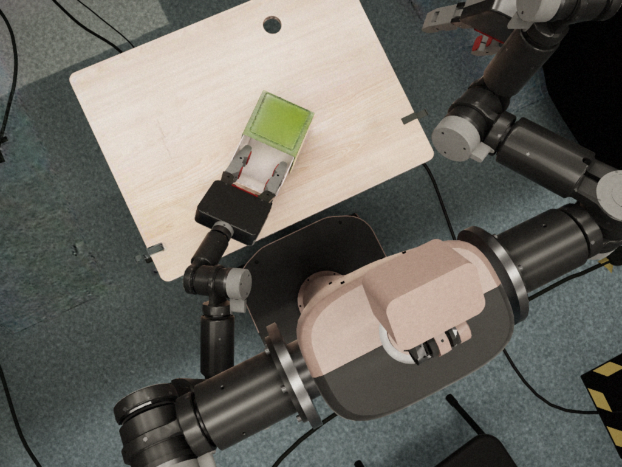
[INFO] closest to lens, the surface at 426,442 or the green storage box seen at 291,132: green storage box seen at 291,132
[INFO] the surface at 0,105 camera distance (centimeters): 198
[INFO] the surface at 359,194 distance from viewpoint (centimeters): 207
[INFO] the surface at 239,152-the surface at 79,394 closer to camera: surface at 239,152
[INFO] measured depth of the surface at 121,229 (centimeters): 198
